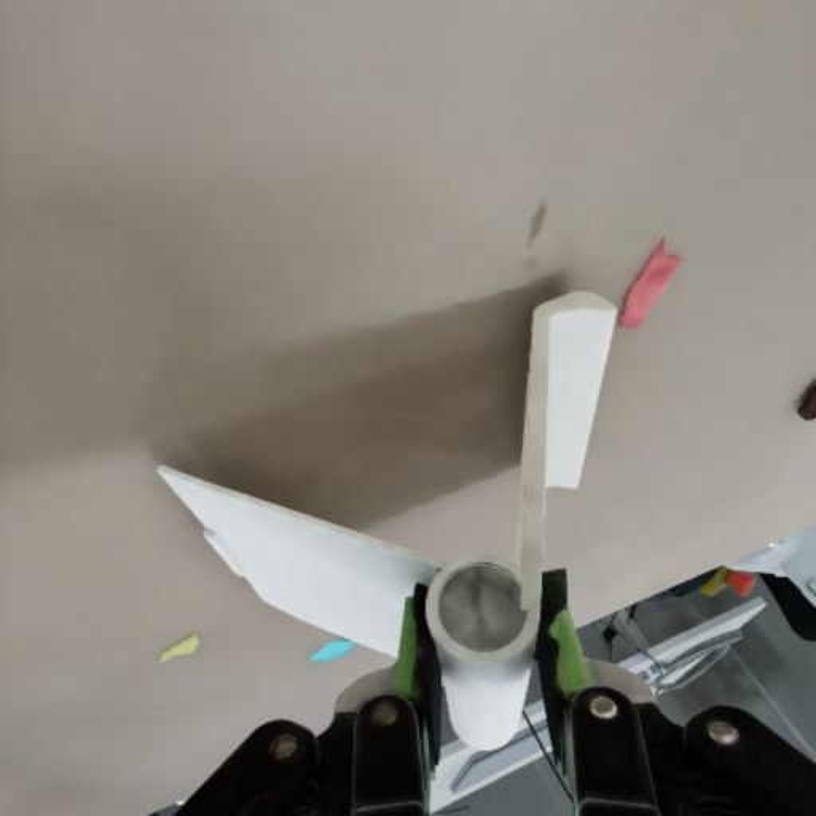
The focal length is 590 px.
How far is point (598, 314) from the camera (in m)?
0.18
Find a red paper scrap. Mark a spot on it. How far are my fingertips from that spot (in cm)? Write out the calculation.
Where the fingertips would meet: at (483, 621), depth ≈ 15.5 cm
Red paper scrap: at (652, 271), depth ≈ 21.3 cm
Forward = object depth - fingertip depth = 21.3 - 15.5 = 5.8 cm
Right of the fingertips ≈ 6.8 cm
Down from the fingertips ≈ -10.6 cm
Straight-line distance = √(forward² + right² + down²) = √(5.8² + 6.8² + (-10.6)²) = 13.9 cm
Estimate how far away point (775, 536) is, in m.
0.63
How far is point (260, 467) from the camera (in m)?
0.20
